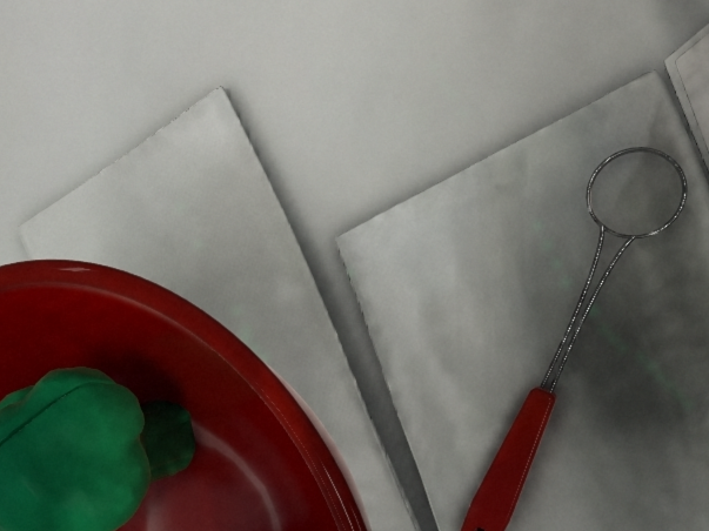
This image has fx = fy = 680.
What's the camera depth reading for the spot at (420, 282)?
A. 18 inches
B. 11 inches
Answer:
B.
Do you think the red-handled kitchen utensil at (524, 430) or the green toy vegetable at (60, 441) is closer to the camera?
A. the green toy vegetable
B. the red-handled kitchen utensil
Answer:
A.
Find the distance between the spot at (158, 246) and the camera.
A. 23 inches
B. 8 inches
C. 13 inches
Answer:
C.
Which one is more in the foreground, the spot at (13, 519) or the spot at (129, 267)?
A. the spot at (129, 267)
B. the spot at (13, 519)
Answer:
B.
